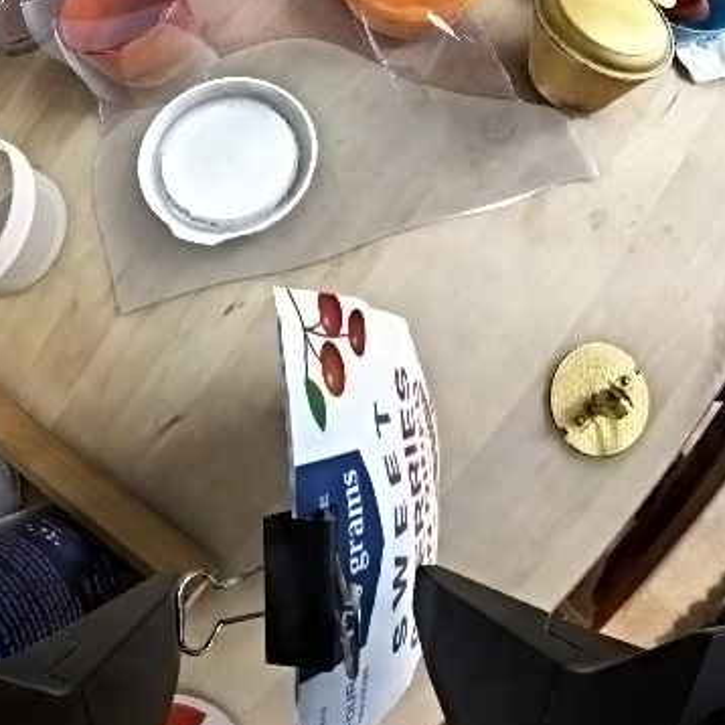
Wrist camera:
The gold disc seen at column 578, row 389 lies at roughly 11.2 inches from the camera.
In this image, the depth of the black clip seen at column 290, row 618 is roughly 4.0 inches.
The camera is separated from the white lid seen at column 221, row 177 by 11.2 inches.
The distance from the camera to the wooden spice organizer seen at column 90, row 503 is 10.0 inches.
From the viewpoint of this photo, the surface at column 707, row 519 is 13.1 inches away.
